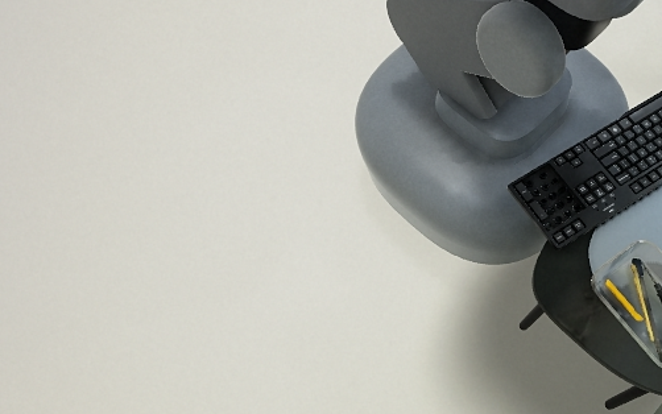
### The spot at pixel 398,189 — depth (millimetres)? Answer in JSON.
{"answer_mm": 1089}

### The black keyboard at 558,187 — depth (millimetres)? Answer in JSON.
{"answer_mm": 771}

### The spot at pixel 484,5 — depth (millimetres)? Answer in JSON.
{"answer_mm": 743}

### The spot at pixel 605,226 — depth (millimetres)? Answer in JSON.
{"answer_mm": 739}

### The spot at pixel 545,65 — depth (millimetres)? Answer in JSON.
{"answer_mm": 675}

